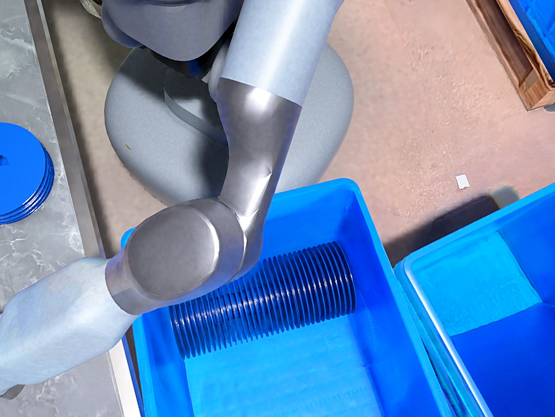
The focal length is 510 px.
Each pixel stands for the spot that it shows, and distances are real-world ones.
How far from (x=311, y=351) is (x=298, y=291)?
0.643 ft

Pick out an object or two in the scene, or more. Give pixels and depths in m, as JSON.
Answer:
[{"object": "wooden pallet", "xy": [521, 59], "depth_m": 1.564}]

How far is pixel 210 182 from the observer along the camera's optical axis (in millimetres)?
1135

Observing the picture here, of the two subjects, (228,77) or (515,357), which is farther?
(515,357)

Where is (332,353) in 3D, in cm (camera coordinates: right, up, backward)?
(13.3, -35.1, -123.6)

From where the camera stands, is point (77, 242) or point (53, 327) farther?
point (77, 242)

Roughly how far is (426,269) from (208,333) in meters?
0.59

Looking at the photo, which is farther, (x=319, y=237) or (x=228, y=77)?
(x=319, y=237)

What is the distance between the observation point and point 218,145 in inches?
45.34

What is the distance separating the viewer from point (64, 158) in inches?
37.74

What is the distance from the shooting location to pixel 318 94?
1212 millimetres

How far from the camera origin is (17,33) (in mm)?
1033

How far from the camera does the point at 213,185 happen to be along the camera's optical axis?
3.720ft

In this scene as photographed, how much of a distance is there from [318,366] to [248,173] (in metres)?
0.84

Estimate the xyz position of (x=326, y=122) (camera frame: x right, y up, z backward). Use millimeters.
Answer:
(115, 200, -1198)

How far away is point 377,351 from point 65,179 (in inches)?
28.57

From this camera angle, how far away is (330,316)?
1180mm

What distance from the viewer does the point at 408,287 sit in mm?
1041
